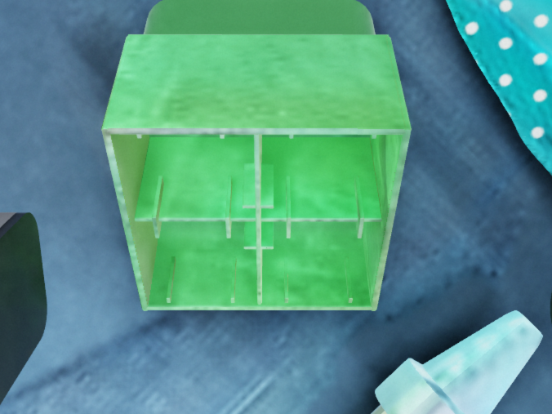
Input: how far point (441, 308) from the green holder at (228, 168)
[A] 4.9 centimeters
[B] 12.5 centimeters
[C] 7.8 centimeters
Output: C
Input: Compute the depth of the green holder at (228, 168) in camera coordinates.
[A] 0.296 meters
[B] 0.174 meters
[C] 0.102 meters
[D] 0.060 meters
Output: B
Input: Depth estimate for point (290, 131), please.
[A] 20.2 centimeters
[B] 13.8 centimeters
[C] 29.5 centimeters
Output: B
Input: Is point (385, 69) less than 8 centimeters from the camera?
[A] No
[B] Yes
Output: A
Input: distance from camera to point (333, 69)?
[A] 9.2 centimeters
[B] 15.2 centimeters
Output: B
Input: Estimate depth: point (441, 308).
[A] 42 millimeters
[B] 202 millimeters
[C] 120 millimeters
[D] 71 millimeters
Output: B
